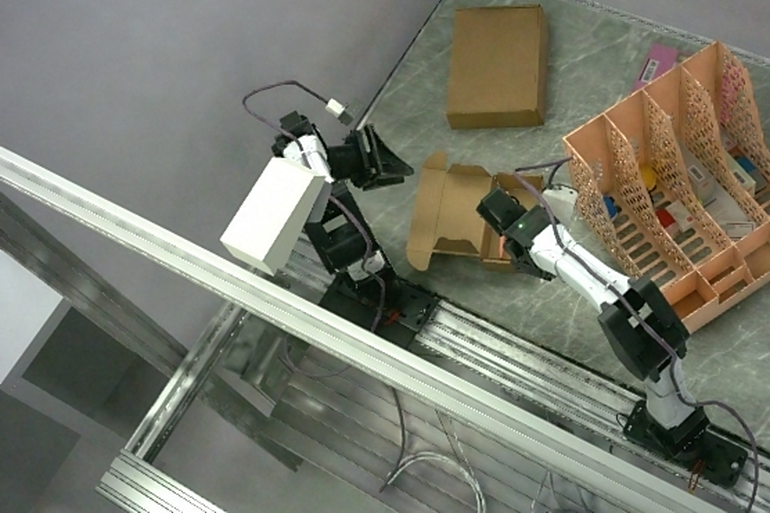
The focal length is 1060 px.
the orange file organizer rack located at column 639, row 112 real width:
0.3 metres
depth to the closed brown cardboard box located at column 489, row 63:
2.2 metres
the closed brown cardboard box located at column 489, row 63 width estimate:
0.2 metres
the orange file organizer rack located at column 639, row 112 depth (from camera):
1.9 metres
